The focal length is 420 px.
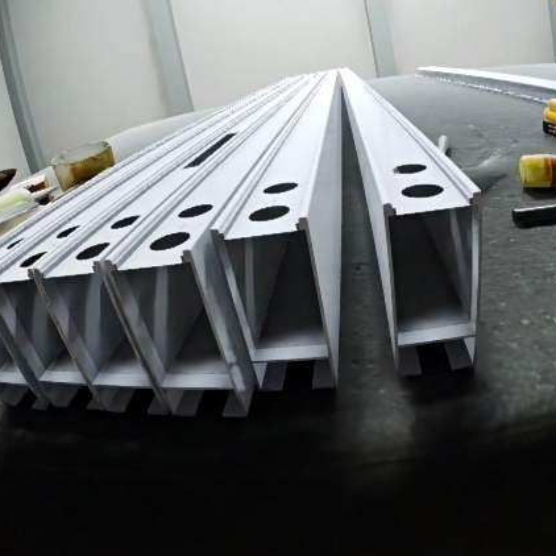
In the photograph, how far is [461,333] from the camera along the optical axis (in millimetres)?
163

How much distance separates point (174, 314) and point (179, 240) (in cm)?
3.8

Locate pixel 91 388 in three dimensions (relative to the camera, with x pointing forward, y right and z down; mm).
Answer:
(184, -89, 54)

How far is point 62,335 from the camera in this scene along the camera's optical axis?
16.9 cm

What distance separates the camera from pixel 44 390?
0.634ft

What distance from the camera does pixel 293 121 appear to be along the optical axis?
1.183 ft

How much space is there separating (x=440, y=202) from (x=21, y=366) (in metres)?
0.206

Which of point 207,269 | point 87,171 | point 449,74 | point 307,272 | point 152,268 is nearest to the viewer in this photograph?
point 207,269

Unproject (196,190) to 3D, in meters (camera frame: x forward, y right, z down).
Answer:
(0.223, -0.044, -0.047)

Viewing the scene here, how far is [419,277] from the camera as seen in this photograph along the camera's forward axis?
0.208m

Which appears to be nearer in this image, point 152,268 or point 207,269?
point 207,269

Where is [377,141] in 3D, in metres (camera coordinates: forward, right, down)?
(0.245, 0.062, -0.083)

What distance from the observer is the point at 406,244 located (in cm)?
24.3

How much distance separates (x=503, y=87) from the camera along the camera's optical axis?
84.5 centimetres

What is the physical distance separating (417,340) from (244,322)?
2.84 inches

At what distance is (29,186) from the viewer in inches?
24.57

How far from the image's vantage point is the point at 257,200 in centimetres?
18.4

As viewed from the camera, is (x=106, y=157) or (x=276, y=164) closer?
(x=276, y=164)

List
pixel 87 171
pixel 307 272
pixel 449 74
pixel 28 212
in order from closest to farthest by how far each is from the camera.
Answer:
pixel 307 272 → pixel 28 212 → pixel 87 171 → pixel 449 74

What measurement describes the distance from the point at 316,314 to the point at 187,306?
0.213 feet

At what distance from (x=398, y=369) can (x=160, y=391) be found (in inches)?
4.12

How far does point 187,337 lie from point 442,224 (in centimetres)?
14.1

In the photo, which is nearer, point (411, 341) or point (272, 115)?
point (411, 341)
